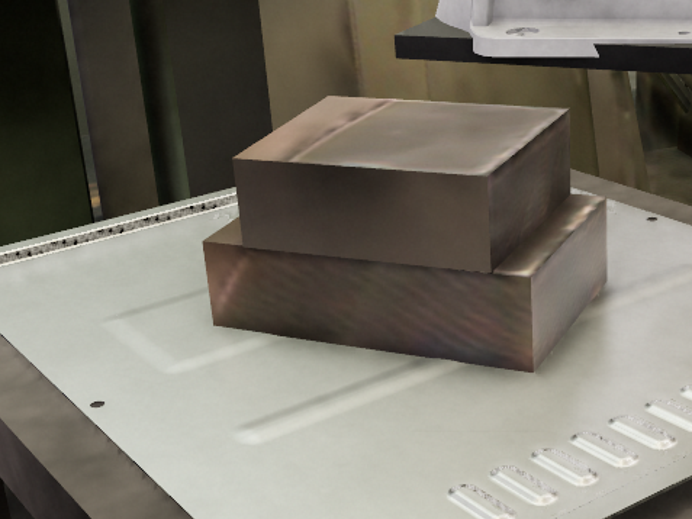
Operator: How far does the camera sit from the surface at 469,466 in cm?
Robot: 33.7
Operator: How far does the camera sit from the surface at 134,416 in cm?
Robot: 37.9
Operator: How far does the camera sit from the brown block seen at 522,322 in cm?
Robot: 37.9
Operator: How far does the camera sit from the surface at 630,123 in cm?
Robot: 217.0
